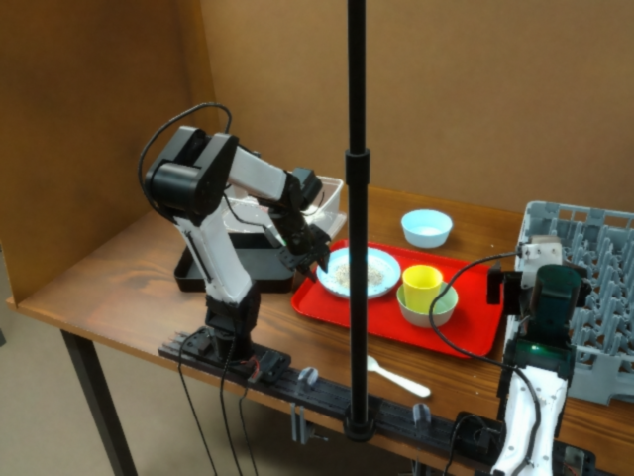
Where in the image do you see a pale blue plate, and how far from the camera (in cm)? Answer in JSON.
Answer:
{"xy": [381, 258], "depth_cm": 132.8}

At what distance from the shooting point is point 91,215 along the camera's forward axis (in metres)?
1.40

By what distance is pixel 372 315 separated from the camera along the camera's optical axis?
3.843ft

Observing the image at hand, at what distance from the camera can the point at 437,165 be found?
1.54m

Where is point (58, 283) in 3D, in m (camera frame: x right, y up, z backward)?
(-0.594, -0.104, -1.322)

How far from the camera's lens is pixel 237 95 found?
5.658 ft

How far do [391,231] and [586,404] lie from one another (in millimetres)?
625

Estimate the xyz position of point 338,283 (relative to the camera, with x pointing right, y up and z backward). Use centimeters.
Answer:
(4.7, -9.9, -126.5)

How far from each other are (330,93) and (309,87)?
6.5cm

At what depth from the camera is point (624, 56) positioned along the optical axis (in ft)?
4.00

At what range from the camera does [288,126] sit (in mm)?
1695

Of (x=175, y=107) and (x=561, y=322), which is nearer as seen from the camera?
(x=561, y=322)

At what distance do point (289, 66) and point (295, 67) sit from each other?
1.9 cm

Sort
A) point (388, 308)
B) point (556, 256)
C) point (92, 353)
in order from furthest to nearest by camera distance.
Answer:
point (92, 353) → point (388, 308) → point (556, 256)

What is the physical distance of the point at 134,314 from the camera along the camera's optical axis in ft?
3.98

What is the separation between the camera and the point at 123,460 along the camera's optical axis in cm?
162.9

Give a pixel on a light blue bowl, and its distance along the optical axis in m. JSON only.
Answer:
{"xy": [439, 228], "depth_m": 1.430}

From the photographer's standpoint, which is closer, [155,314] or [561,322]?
[561,322]

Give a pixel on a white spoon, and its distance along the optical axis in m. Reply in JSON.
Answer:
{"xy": [423, 390], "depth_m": 0.993}

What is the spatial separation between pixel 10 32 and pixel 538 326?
1106 mm
